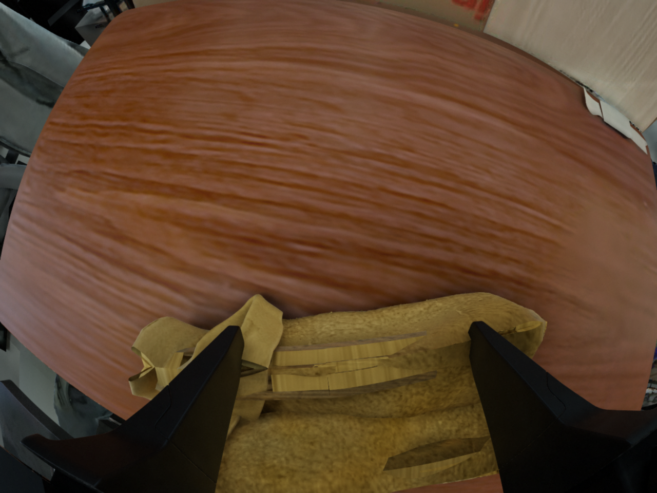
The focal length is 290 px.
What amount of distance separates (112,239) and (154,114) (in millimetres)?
88

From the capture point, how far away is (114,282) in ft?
0.474

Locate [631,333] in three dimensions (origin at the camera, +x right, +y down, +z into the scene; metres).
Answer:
(0.239, 0.069, 0.136)

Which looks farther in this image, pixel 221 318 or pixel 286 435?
pixel 221 318

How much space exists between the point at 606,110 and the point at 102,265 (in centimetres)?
42.3

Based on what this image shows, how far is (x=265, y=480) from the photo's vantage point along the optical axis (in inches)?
3.28

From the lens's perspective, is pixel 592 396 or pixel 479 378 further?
pixel 592 396

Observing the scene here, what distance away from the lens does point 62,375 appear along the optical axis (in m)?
0.133

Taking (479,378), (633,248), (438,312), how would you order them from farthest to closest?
(633,248) > (438,312) > (479,378)

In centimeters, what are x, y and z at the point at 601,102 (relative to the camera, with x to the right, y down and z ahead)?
(25.5, -13.4, 16.6)

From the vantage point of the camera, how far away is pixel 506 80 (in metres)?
0.168

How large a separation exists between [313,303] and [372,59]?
0.160m

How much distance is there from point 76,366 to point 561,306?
31.8cm

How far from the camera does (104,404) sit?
0.431ft

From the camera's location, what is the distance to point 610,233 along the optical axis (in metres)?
0.149

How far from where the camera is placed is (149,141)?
15.9cm

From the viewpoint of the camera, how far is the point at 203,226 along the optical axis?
0.150 metres
